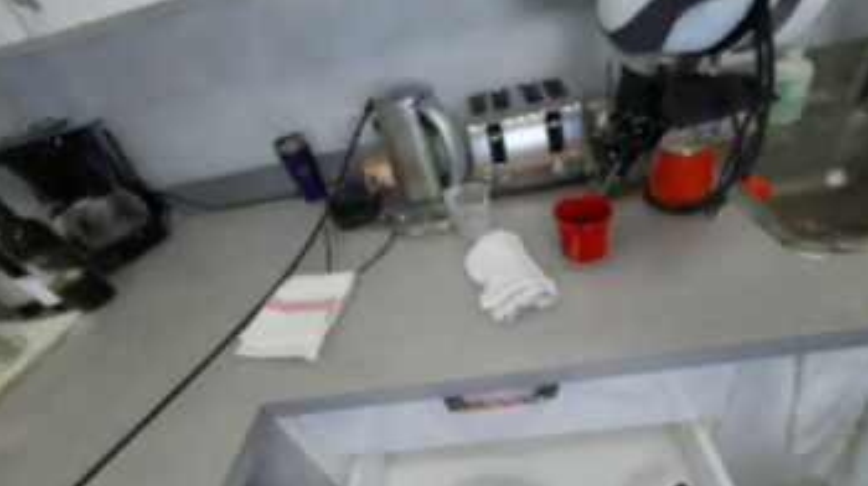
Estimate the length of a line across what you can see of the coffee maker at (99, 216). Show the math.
Physical size ~ 13.3 cm
Edge pixels: (89, 191), (109, 242)
Size in the image = sqrt((109 - 89)**2 + (242 - 191)**2) = 55 px
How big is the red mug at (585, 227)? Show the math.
Physical size ~ 11.5 cm
Edge pixels: (579, 196), (592, 262)
Size in the image = sqrt((592 - 579)**2 + (262 - 196)**2) = 67 px
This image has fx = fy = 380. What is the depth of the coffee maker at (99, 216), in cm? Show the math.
Depth = focal length * physical size / size in the image = 380 * 13.3 / 55 = 91.9 cm
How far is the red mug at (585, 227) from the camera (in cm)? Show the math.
Depth = focal length * physical size / size in the image = 380 * 11.5 / 67 = 65.2 cm
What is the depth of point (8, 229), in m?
0.719
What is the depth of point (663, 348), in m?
0.468
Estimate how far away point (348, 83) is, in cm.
94.1
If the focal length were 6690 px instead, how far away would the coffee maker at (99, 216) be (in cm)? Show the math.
Depth = focal length * physical size / size in the image = 6690 * 13.3 / 55 = 1617.8 cm
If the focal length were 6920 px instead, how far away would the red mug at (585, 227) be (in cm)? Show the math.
Depth = focal length * physical size / size in the image = 6920 * 11.5 / 67 = 1187.8 cm
